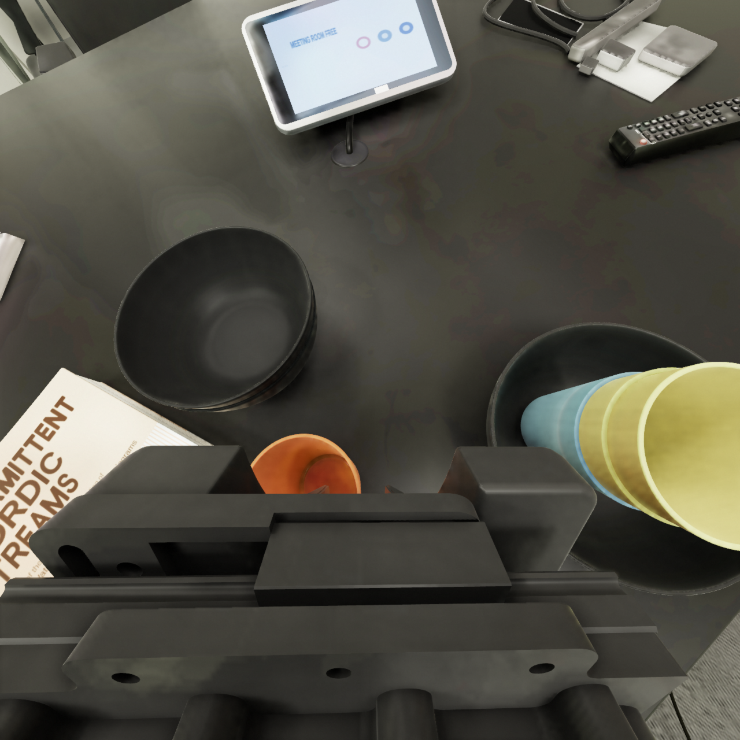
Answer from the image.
### If the hand keeps moving straight where it points, how far until the fingertips are level with the black bowl at x=196, y=311? Report lengths in mm.
179 mm

### Is the black bowl at x=196, y=311 further left than the gripper is? Return a boolean.
True

### Specify the displacement of the fingertips to the surface at x=686, y=391, resolved along the gripper's left-right, up-down and forward-back axes. Report lengths in mm.
182 mm to the right, 55 mm up and 16 mm forward

### Operator question: is the surface at x=304, y=467 on the right of the gripper? Return a boolean.
False

### How deep is the surface at x=60, y=329 relative to the fingertips, in the gripper's pointing direction? Report lengths in mm.
219 mm

